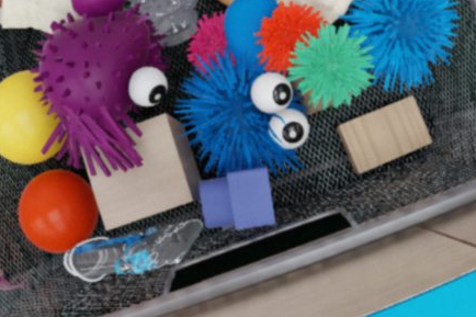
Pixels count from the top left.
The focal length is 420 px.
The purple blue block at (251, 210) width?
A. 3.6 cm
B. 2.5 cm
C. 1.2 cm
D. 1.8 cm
A. 3.6 cm
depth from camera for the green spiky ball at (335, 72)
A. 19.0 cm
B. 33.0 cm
A. 19.0 cm
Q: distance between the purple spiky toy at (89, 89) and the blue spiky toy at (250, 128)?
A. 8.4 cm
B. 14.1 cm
A. 8.4 cm
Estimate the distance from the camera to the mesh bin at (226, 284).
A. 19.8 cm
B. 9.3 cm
A. 19.8 cm
